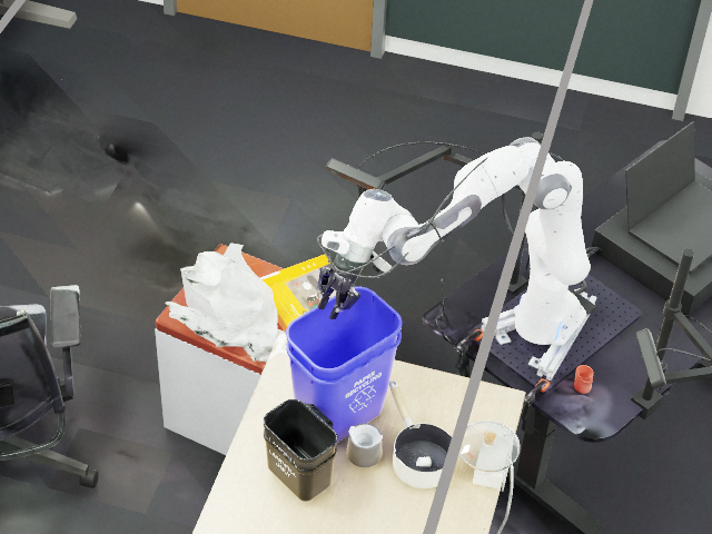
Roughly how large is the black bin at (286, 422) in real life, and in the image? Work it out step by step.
True span ≈ 19.6 cm
Edges: (275, 406), (328, 458)
Span in the image = √((328 - 275)² + (458 - 406)²) = 74 px
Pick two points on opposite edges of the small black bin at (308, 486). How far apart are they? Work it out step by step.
True span ≈ 18.1 cm
Edges: (267, 460), (332, 477)
Span in the image = √((332 - 267)² + (477 - 460)²) = 67 px
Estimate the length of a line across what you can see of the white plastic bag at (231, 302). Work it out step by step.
True span ≈ 24.3 cm
Edges: (207, 339), (252, 271)
Span in the image = √((252 - 207)² + (339 - 271)²) = 82 px
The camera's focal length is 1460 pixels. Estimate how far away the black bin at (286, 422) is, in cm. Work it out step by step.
Depth = focal length × true span / span in the image = 1460 × 19.6 / 74 = 386.7 cm
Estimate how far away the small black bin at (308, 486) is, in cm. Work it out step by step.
Depth = focal length × true span / span in the image = 1460 × 18.1 / 67 = 394.4 cm
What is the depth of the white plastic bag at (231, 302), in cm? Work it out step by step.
Depth = focal length × true span / span in the image = 1460 × 24.3 / 82 = 432.7 cm
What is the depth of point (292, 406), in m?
3.830
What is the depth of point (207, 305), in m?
4.346
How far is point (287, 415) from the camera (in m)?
3.848
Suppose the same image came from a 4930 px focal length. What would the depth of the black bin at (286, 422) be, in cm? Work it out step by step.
Depth = focal length × true span / span in the image = 4930 × 19.6 / 74 = 1305.8 cm
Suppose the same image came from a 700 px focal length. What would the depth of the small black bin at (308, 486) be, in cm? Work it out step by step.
Depth = focal length × true span / span in the image = 700 × 18.1 / 67 = 189.1 cm
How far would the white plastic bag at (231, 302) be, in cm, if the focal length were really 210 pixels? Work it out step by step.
Depth = focal length × true span / span in the image = 210 × 24.3 / 82 = 62.2 cm
